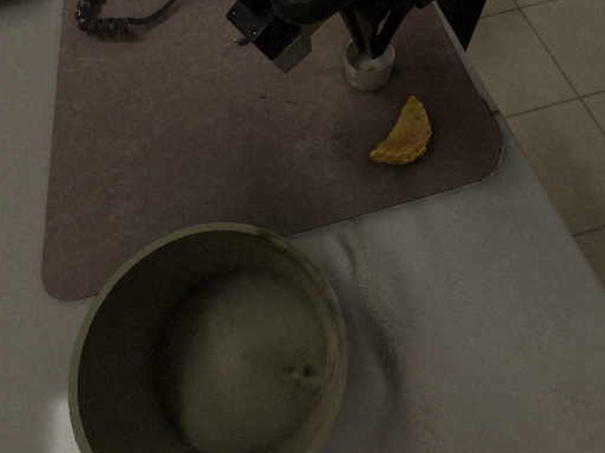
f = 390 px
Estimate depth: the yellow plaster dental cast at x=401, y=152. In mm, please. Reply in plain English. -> Approximately 316 mm.
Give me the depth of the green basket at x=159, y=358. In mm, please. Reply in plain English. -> About 292 mm.
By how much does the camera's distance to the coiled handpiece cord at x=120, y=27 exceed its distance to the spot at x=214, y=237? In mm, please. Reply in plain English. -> Close to 130 mm.
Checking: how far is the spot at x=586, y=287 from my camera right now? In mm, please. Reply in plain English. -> Maybe 279 mm.
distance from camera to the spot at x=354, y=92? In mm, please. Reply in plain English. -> About 351 mm from the camera.
